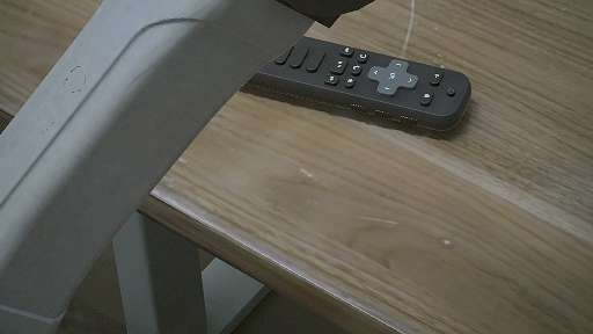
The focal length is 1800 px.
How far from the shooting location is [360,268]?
0.95 m

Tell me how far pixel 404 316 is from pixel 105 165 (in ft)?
0.84

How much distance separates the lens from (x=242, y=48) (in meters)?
0.71

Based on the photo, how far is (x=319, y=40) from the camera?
1.05 m

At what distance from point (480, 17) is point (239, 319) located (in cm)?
99.4

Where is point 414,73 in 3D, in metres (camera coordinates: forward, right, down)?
(1.030, 0.067, -0.053)

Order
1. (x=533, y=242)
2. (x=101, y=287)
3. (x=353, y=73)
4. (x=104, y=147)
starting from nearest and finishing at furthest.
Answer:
(x=104, y=147)
(x=533, y=242)
(x=353, y=73)
(x=101, y=287)

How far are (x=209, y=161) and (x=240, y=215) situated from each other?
4.5 centimetres

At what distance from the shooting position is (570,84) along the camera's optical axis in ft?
3.43

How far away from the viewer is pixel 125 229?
1809mm

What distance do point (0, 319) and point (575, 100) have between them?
41.8 cm

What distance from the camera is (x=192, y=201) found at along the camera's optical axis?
3.254 feet

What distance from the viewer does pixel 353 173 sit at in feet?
3.29

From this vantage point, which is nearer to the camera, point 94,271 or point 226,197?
point 226,197

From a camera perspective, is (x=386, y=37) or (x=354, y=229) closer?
(x=354, y=229)

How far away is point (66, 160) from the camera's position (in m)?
0.72

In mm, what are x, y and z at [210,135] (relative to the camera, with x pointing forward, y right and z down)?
(1027, -49, -18)

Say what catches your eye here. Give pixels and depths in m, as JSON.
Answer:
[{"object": "black tv remote", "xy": [388, 78], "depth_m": 1.023}]
